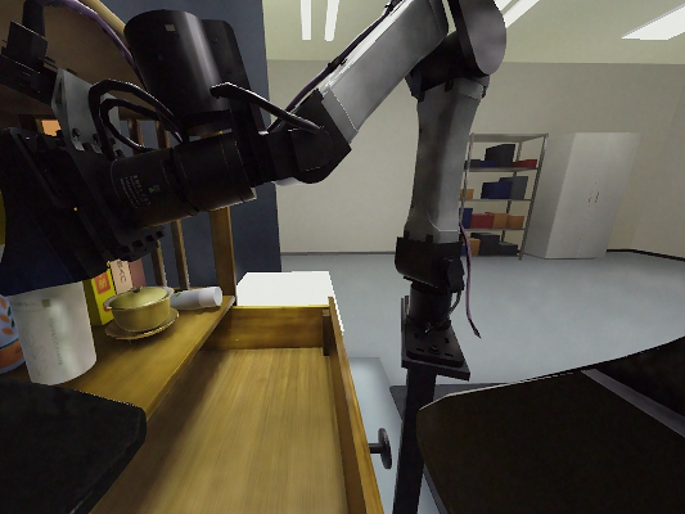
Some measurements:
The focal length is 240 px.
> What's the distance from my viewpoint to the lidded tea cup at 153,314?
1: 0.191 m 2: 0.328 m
2
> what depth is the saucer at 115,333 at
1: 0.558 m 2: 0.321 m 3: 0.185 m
2
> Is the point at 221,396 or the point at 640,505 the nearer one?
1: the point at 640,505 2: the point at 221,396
1
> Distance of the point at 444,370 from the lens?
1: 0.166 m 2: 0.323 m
2
